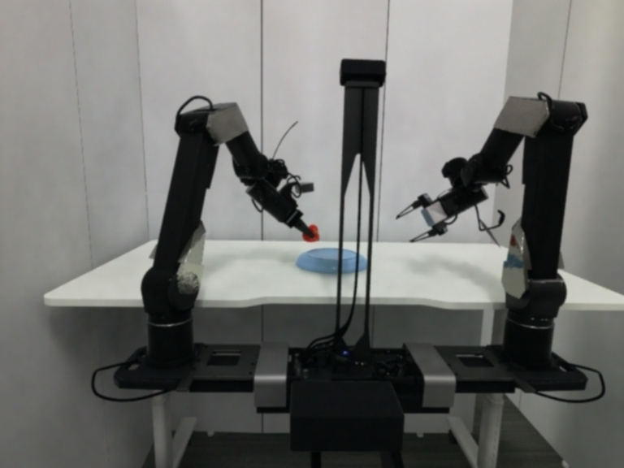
1. Straight-line distance, the surface at (281, 115) to the blue plate at (323, 264)? Use a full sentence.
As the crow flies, the surface at (281, 115) to the blue plate at (323, 264) is 57.8 cm.
2. So how far away from us is the blue plate at (323, 264) in this picture? Use a full sentence.
The blue plate at (323, 264) has a depth from the camera of 95.1 cm.
3. how far apart the surface at (372, 280) and the surface at (254, 444)
Use a full sentence.
Going straight from the surface at (372, 280) to the surface at (254, 444) covers 92.0 cm.
4. The surface at (211, 203) and the surface at (590, 199): distance? Use a full sentence.
A string stretched from the surface at (211, 203) to the surface at (590, 199) would measure 124.8 cm.
